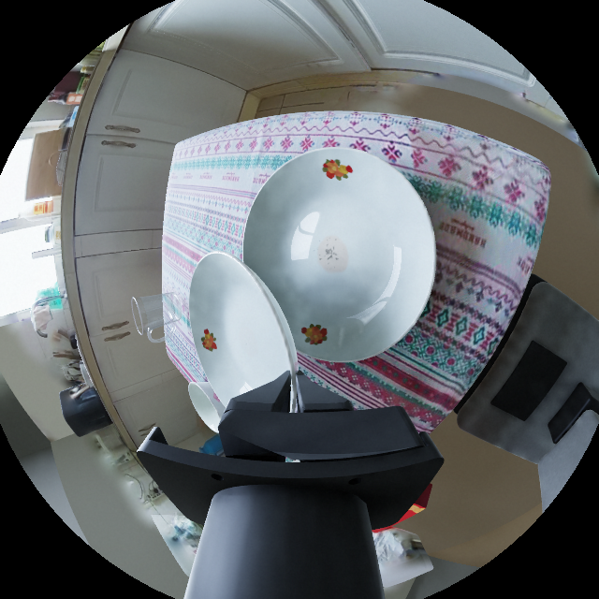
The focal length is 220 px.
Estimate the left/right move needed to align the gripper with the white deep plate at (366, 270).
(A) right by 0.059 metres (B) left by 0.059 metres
(A)
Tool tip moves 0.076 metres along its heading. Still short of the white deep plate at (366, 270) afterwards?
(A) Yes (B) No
(B)
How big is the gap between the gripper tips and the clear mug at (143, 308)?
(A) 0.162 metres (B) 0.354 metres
(B)
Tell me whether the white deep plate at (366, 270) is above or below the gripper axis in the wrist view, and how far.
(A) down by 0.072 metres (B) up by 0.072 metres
(B)
